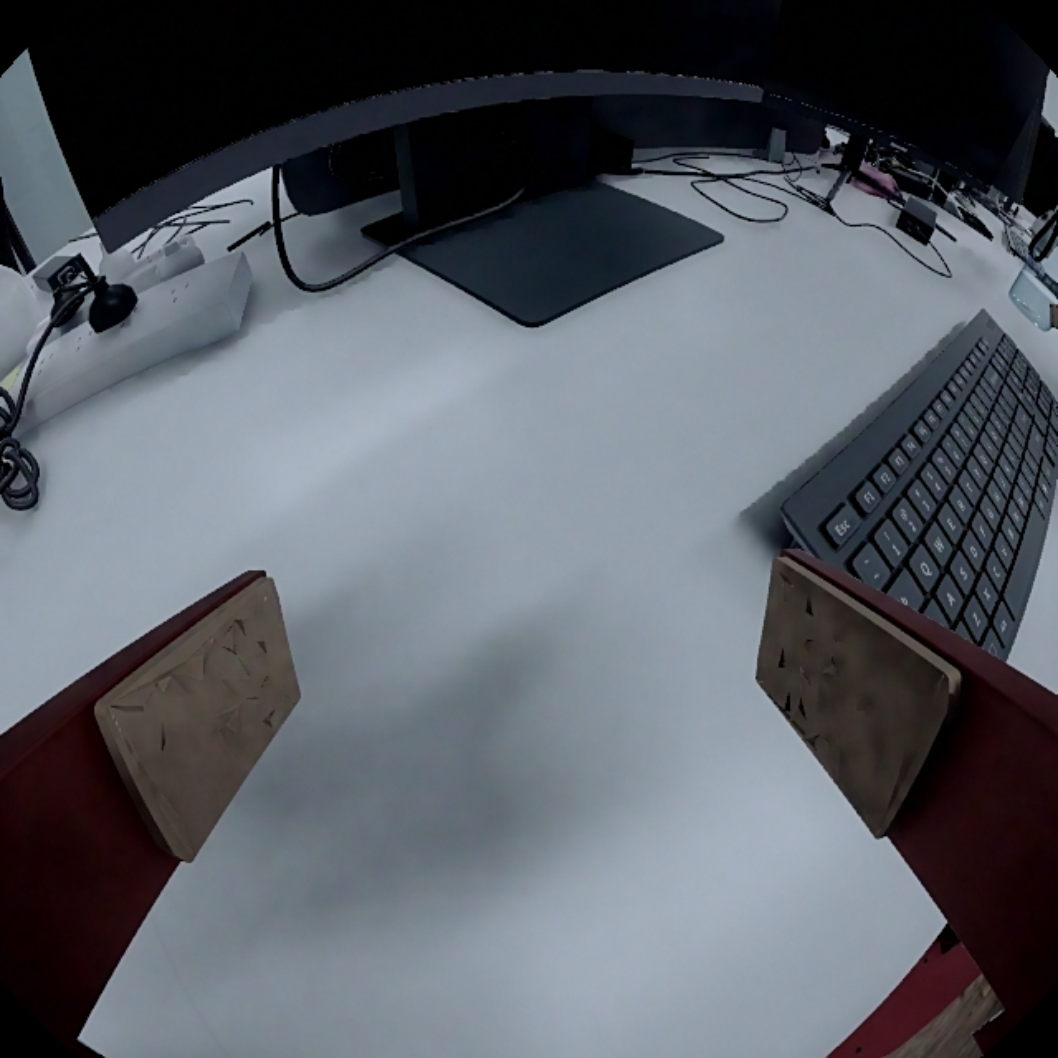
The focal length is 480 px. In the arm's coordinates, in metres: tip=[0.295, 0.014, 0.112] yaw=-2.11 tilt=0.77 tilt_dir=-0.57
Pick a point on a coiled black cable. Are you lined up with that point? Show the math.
Coiled black cable: pixel (17, 460)
Spot straight below the gripper: (523, 716)
Gap right in the picture ≈ -0.321 m
Gap up in the picture ≈ 0.119 m
Picture right, in the arm's axes = (cos(yaw), sin(yaw)) = (cos(-2.11), sin(-2.11)) = (-0.513, -0.858)
Picture up, in the arm's axes = (-sin(yaw), cos(yaw)) = (0.858, -0.513)
Move = gap right × picture right + gap up × picture up = -0.321 × (-0.513, -0.858) + 0.119 × (0.858, -0.513) = (0.267, 0.214) m
Goal = tip + move = (0.295, 0.014) + (0.267, 0.214) = (0.562, 0.228) m
Distance to move = √(0.267² + 0.214²) = 0.342 m
Lined up (within 0.02 m)? 0.342 ≥ 0.02, so no
